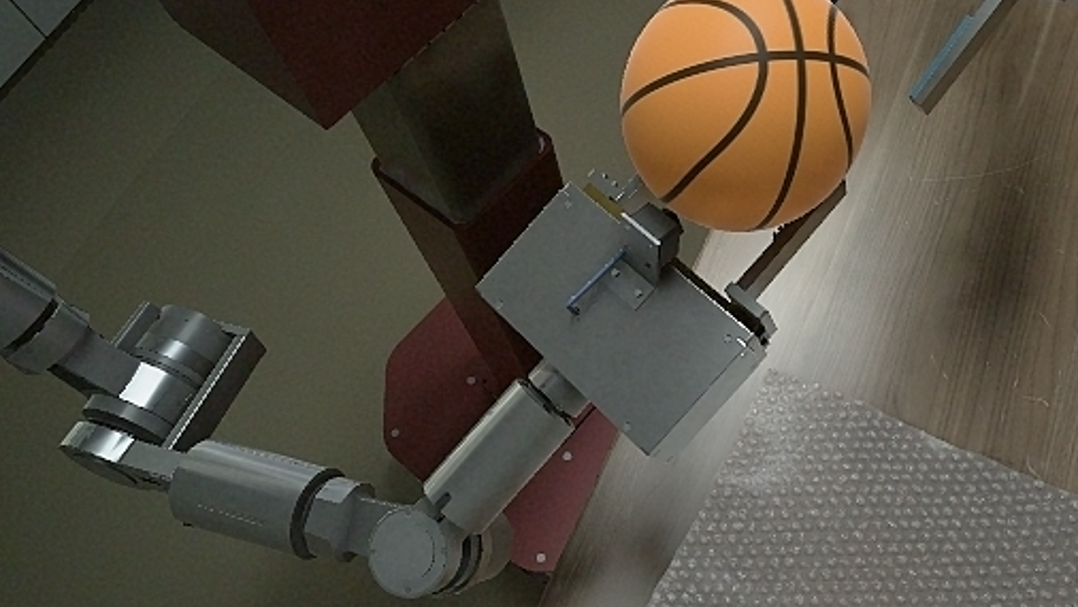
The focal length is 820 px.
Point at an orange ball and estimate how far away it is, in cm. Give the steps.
Location: (778, 133)
Edges: (653, 193), (838, 8)
Apparent size = sqrt((838 - 653)^2 + (193 - 8)^2) = 262 px
Actual size ≈ 11.4 cm
Distance = focal length * actual size / apparent size = 820 * 11.4 / 262 = 35.7 cm
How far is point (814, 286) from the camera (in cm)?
70.3
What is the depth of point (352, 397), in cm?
166.0
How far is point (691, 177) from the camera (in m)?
0.369
